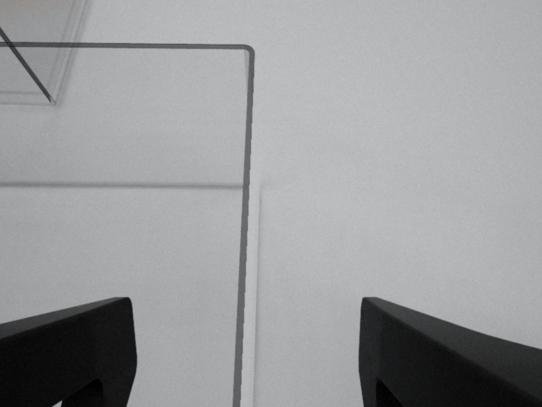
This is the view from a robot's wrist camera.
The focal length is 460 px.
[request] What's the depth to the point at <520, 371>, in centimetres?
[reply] 3.4 cm
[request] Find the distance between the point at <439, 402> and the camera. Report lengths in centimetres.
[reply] 4.3 cm
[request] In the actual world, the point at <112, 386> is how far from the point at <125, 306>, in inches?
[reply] 0.5 in
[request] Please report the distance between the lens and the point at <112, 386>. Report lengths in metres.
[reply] 0.072 m
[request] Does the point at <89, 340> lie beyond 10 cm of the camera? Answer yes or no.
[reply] No
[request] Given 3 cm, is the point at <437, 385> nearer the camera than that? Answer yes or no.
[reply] No
